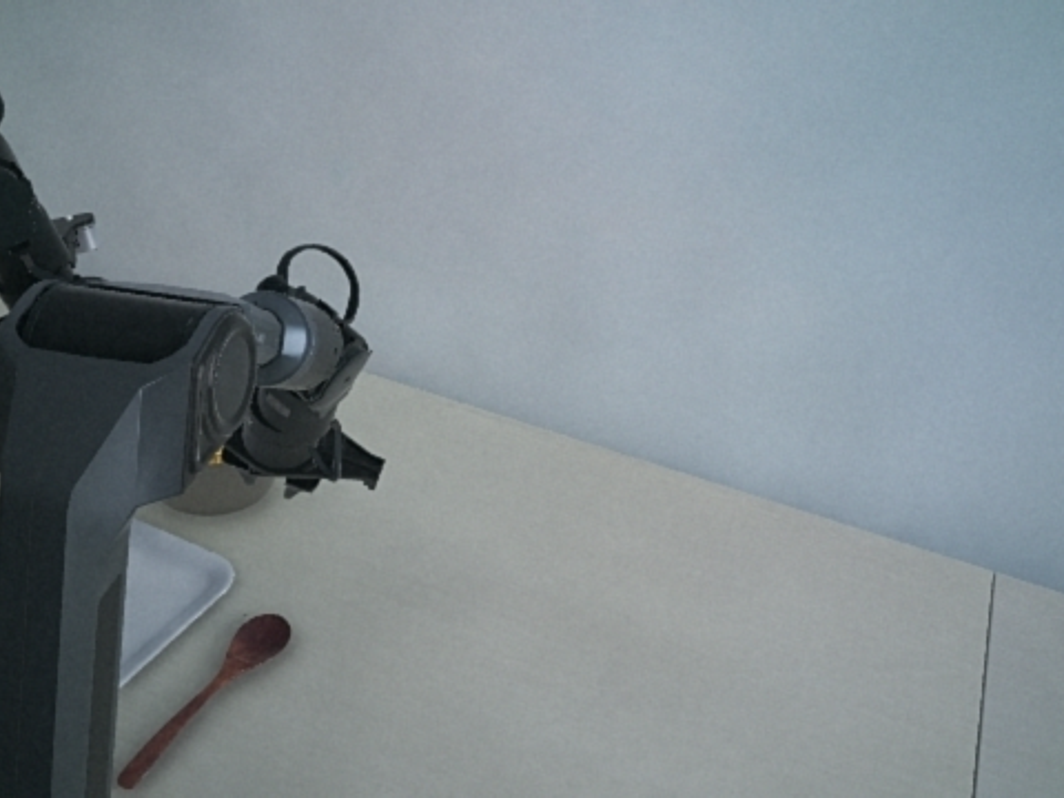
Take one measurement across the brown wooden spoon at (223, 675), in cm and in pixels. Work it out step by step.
True size ≈ 18.0 cm
Opposite edges: (117, 782), (283, 616)
Size in the image = √((283 − 117)² + (782 − 616)²) = 235 px
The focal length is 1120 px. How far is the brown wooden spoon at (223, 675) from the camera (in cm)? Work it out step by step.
Distance = focal length × true size / size in the image = 1120 × 18.0 / 235 = 85.8 cm
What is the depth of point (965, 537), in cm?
106.0
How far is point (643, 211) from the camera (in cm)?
103.5
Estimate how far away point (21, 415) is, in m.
0.45
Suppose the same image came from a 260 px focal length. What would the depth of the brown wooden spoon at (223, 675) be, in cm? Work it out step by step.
Distance = focal length × true size / size in the image = 260 × 18.0 / 235 = 19.9 cm
